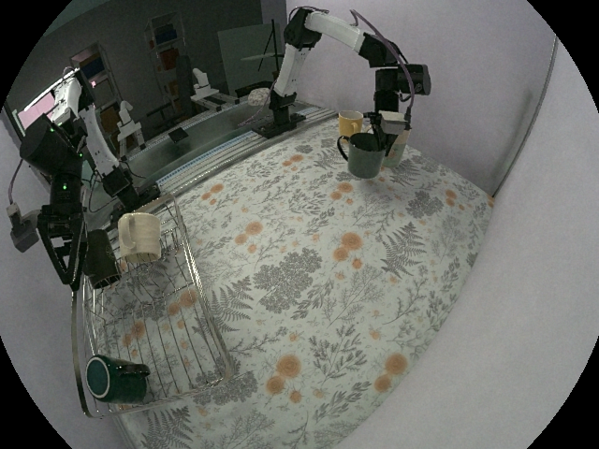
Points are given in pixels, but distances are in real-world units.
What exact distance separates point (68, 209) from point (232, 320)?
0.32m

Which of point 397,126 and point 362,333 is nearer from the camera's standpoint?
point 362,333

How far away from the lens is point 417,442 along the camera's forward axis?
0.10 meters

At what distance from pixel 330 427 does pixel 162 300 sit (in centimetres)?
40.2

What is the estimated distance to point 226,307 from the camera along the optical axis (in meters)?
0.38

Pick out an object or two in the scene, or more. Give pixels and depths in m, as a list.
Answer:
- dark green cup (122, 378): 0.202 m
- metal wire dish rack (214, 336): 0.246 m
- grey-green cup (366, 159): 0.465 m

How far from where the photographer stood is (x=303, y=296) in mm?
389

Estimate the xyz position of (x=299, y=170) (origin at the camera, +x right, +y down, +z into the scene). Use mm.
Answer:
(-1, -156, 624)

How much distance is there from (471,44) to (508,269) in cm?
60.8

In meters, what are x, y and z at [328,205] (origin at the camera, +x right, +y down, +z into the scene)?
(0.069, -0.047, 0.529)

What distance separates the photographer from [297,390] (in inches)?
11.06

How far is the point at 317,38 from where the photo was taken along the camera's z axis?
46.8 centimetres

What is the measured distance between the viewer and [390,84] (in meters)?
0.38

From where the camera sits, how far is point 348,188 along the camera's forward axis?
0.56 meters

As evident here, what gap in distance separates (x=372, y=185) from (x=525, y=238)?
41.7 centimetres

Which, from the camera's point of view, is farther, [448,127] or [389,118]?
[448,127]

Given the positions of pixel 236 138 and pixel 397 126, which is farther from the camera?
pixel 236 138

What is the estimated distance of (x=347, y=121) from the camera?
62.8 centimetres
